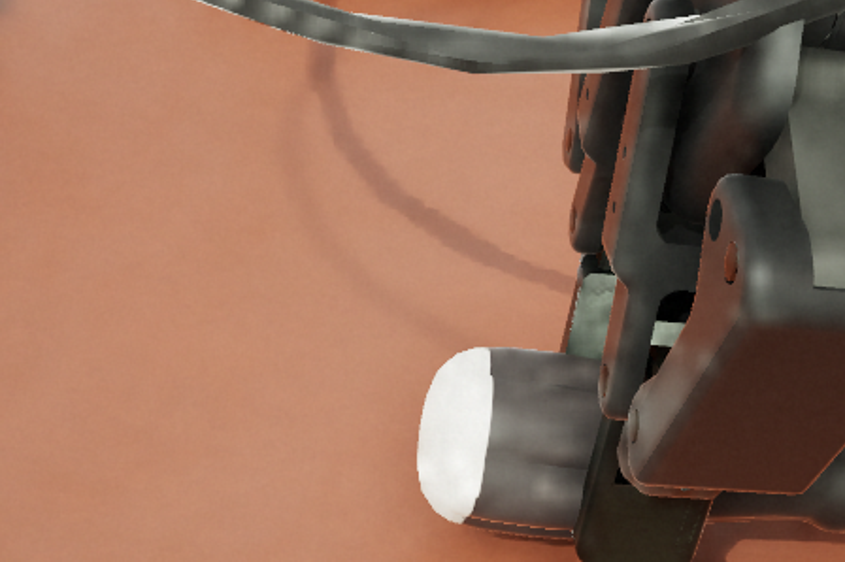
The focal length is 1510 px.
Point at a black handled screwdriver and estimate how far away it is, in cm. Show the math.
Location: (513, 464)
Edge pixels: (495, 531), (521, 349)
Apparent span = √((521 − 495)² + (531 − 349)²) = 184 px
Physical span ≈ 3.3 cm
Distance from the camera = focal length × physical span ÷ apparent span = 1510 × 3.3 ÷ 184 = 27.1 cm
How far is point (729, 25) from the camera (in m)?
0.19
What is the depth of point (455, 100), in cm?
42.0
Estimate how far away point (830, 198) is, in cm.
19.0
